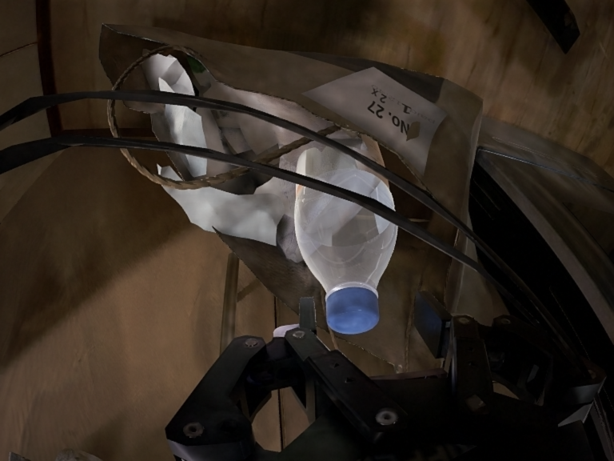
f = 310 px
Which is farther out, pixel column 185, row 132 or pixel column 317, row 305? Answer in a sentence. Answer: When pixel column 185, row 132 and pixel column 317, row 305 are compared by camera distance, the farther is pixel column 317, row 305.
depth from camera for pixel column 83, row 310
Answer in a sentence. Answer: From the lens, pixel column 83, row 310 is about 25.6 cm away.
Is pixel column 427, row 367 set back farther from the camera than pixel column 301, row 105? (yes/no) Answer: Yes
What is the depth value of pixel column 496, row 394? Answer in a sentence. Answer: The estimated depth of pixel column 496, row 394 from the camera is 7.5 cm.
How far do you reckon pixel column 83, row 310 is from pixel column 427, row 367? Answer in a sentence. Answer: distance from pixel column 83, row 310 to pixel column 427, row 367 is roughly 33.4 cm
